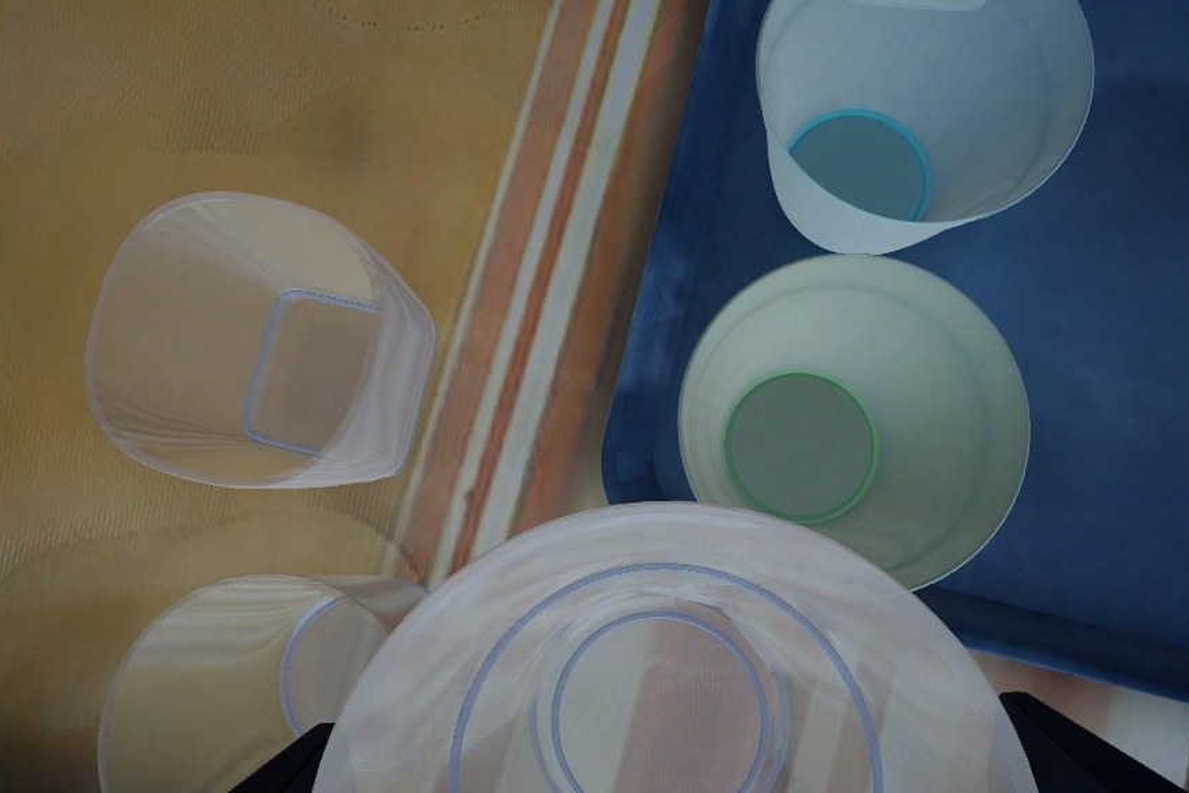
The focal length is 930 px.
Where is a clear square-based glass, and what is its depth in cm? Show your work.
Position in the image: (185, 314)
Opposite edges: (96, 304), (426, 388)
Span in pixels = sqrt((426 - 96)**2 + (388 - 304)**2) = 341 px
Physical span ~ 8.5 cm
Distance = focal length * physical span / span in pixels = 930 * 8.5 / 341 = 23.2 cm
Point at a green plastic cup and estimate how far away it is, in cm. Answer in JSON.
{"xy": [910, 417], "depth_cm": 24.9}
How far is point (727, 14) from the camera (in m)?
0.279
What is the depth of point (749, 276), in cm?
27.9
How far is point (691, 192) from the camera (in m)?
0.275
